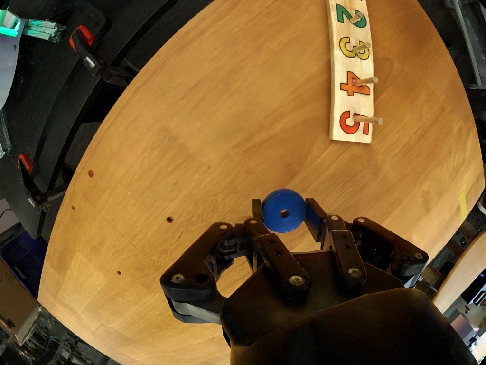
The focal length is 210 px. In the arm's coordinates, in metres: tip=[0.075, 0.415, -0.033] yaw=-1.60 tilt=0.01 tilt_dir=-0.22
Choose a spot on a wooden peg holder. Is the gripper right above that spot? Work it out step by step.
Wooden peg holder: at (350, 16)
Going straight down, the gripper lands at: (271, 184)
Error right in the image ≈ 0.095 m
Error up in the image ≈ 0.209 m
Image right, in the arm's axes = (cos(yaw), sin(yaw)) = (cos(-1.60), sin(-1.60)) = (-0.029, -1.000)
Image up, in the arm's axes = (-sin(yaw), cos(yaw)) = (1.000, -0.029)
Move = error right × image right + error up × image up = 0.095 × (-0.029, -1.000) + 0.209 × (1.000, -0.029) = (0.206, -0.101) m
Target = tip + move = (0.075, 0.415) + (0.206, -0.101) = (0.281, 0.314) m
Distance to move = √(0.206² + (-0.101)²) = 0.229 m
Lined up (within 0.02 m)? 0.229 ≥ 0.02, so no
